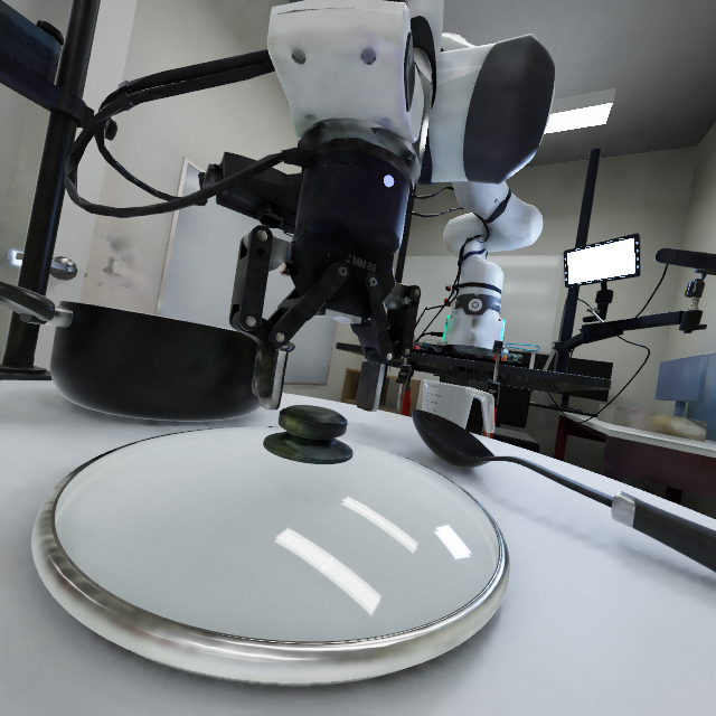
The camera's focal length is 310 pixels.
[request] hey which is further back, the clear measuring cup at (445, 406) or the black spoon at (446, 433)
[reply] the clear measuring cup
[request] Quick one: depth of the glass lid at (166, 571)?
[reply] about 9.9 centimeters
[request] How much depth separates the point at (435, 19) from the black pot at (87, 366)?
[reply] about 9.2 centimeters
